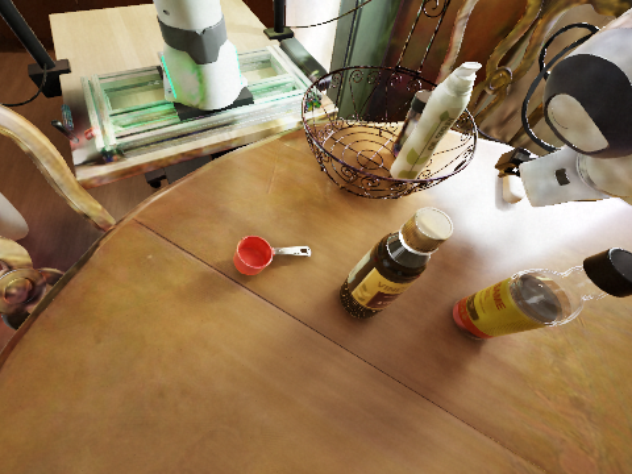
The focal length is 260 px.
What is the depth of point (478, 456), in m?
0.30
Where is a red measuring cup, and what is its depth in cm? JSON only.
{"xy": [258, 256], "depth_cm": 41.1}
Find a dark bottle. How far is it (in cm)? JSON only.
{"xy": [390, 266], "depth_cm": 24.8}
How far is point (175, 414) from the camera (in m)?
0.31
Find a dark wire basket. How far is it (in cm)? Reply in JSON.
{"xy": [466, 113], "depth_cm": 45.7}
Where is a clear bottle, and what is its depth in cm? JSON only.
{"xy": [518, 307], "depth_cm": 28.1}
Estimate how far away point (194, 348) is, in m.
0.34
